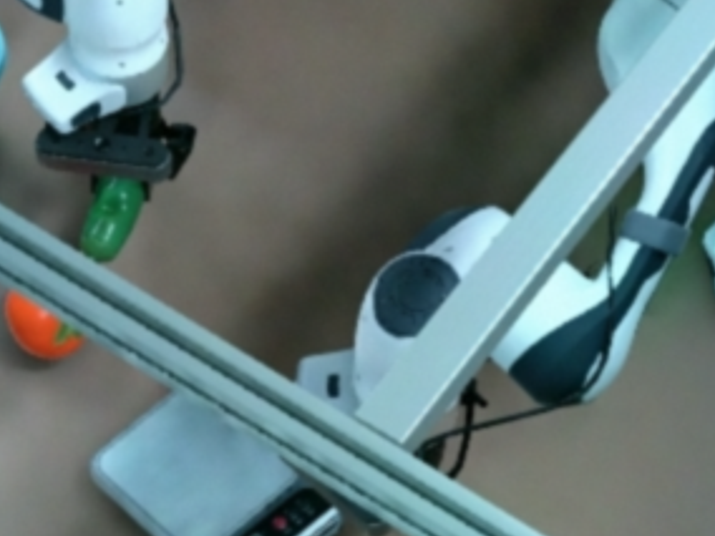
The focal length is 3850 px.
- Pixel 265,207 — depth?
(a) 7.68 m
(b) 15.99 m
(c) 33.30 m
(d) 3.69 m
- d
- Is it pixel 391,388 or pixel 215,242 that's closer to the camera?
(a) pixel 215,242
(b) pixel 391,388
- b
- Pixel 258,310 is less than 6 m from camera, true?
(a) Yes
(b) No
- a
